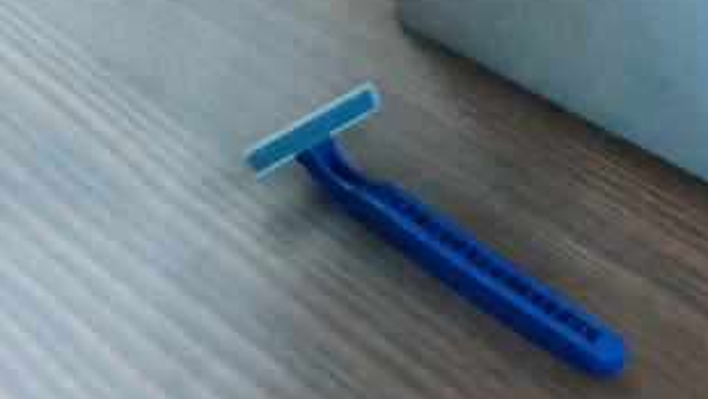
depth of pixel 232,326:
40.3 cm.
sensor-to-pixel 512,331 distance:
40.1 cm.
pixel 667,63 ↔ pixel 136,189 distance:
14.6 cm.
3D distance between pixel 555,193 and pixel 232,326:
9.9 cm.
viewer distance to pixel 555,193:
44.4 cm.
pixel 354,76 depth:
48.9 cm.
